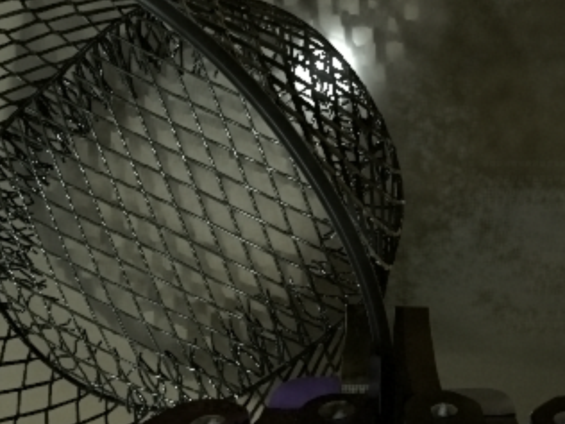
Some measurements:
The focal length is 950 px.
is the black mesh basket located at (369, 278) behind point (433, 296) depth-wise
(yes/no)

no

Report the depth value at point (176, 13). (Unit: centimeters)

about 15.8 centimeters

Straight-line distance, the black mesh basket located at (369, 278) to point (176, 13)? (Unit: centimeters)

about 5.5 centimeters

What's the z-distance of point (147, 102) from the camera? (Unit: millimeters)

about 323 millimeters

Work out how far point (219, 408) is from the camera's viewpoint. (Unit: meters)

about 0.146 meters

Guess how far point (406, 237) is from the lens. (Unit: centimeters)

about 31.2 centimeters

